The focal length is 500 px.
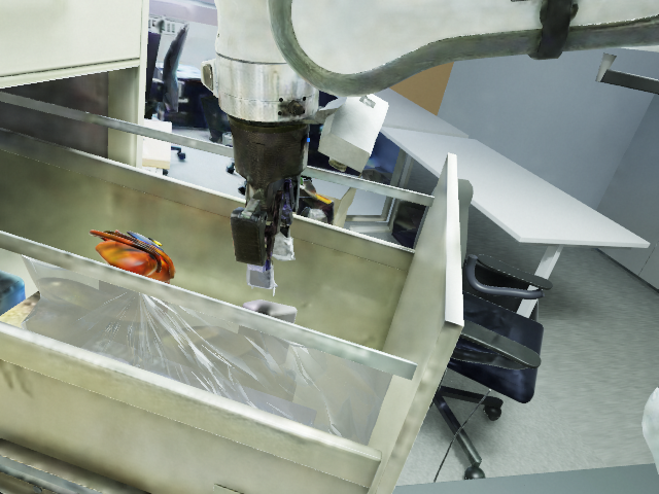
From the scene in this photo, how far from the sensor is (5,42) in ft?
1.343

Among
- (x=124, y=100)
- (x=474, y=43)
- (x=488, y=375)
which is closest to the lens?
(x=474, y=43)

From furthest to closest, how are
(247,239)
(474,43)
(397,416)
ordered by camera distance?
(247,239) > (397,416) > (474,43)

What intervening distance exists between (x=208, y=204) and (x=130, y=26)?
220mm

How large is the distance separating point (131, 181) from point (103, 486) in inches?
15.08

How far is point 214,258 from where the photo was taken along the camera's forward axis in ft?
2.219

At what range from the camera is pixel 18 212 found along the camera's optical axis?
28.27 inches

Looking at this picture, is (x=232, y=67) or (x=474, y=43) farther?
(x=232, y=67)

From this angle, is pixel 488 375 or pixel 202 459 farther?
pixel 488 375

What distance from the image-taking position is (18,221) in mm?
725

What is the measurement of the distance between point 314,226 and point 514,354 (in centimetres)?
112.1

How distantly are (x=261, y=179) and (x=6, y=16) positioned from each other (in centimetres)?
23.8

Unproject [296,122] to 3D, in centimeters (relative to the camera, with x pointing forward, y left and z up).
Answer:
(42.7, 2.8, 10.5)

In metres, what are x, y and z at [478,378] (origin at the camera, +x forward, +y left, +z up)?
(1.677, -0.496, -0.438)

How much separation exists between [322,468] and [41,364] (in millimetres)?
212

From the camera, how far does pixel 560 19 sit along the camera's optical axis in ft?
0.878

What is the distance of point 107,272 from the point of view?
0.315 metres

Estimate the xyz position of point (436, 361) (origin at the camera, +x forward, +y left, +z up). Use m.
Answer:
(0.271, -0.058, -0.062)

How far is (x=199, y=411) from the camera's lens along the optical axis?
343 millimetres

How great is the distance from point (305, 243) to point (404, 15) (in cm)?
38.9

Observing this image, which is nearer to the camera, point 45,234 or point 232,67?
point 232,67

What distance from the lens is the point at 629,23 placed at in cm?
27.0

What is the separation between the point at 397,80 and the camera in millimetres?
305
